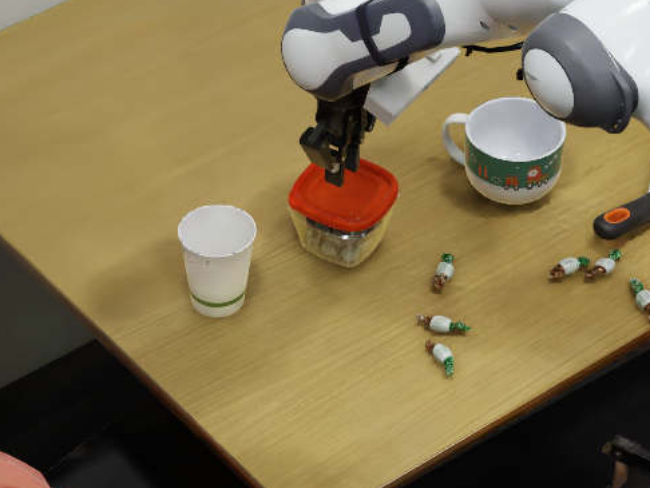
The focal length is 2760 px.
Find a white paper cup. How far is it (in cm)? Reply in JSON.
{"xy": [217, 238], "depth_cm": 316.8}
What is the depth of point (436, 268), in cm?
323.4
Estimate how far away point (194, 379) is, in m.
3.092
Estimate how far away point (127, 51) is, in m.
3.504
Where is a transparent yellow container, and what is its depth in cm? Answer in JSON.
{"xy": [321, 239], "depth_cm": 320.0}
